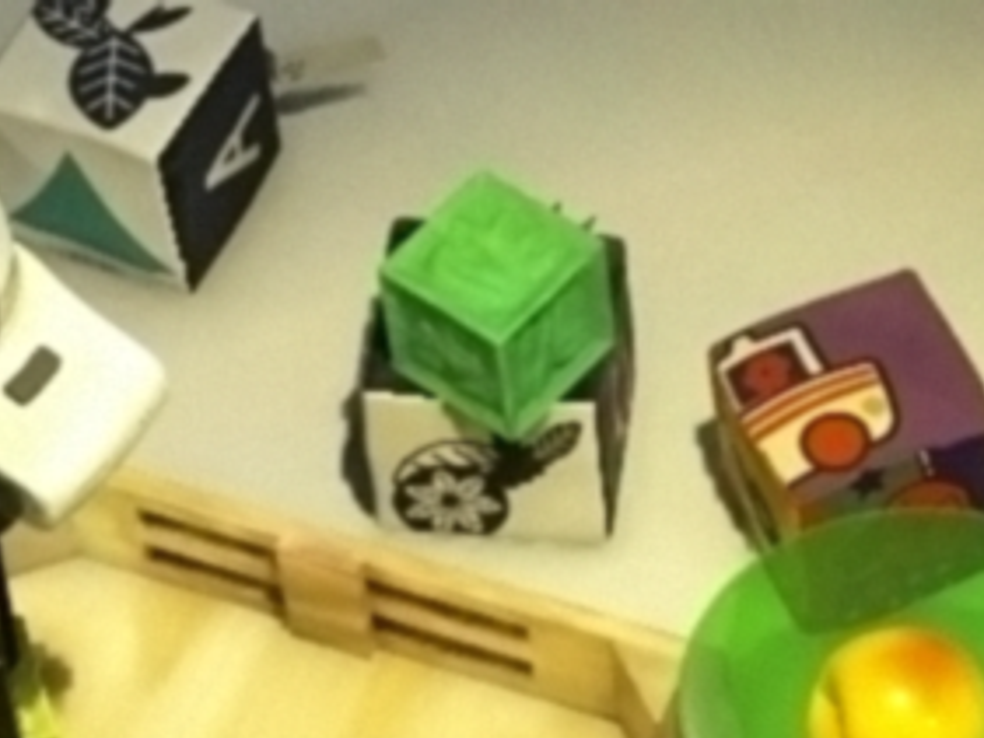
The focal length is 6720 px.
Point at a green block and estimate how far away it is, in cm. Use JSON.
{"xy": [523, 323], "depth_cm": 218.9}
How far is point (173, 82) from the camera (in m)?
2.338
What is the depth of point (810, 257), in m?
2.358
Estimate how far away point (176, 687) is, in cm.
228.3
